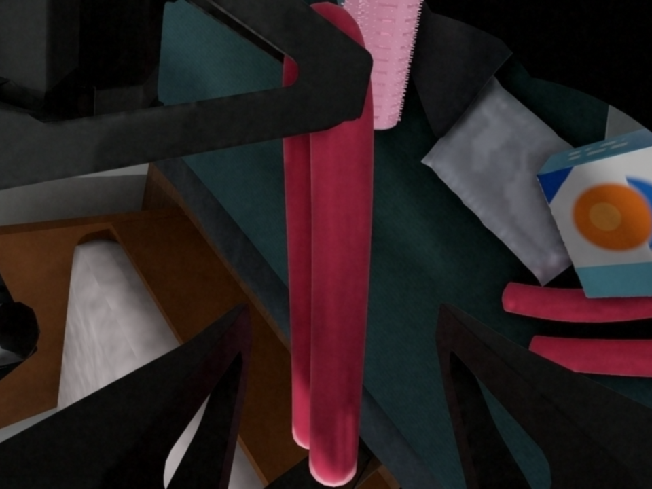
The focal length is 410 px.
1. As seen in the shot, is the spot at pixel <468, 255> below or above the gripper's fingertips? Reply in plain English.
The spot at pixel <468, 255> appears above the gripper's fingertips in the shot.
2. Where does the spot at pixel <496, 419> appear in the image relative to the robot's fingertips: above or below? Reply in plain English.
In the image, the spot at pixel <496, 419> is below the robot's fingertips.
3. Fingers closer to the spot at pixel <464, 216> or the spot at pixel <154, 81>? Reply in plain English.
The spot at pixel <154, 81> sits closer.
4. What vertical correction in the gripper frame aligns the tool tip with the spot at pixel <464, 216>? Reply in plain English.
Shift 0.014 metres down.
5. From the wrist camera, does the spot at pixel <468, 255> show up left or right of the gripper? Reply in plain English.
Right for the spot at pixel <468, 255>.
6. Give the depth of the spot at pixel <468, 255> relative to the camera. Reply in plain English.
It's about 0.224 metres away.
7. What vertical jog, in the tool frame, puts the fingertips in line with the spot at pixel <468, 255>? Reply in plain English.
Move 0.033 metres down.
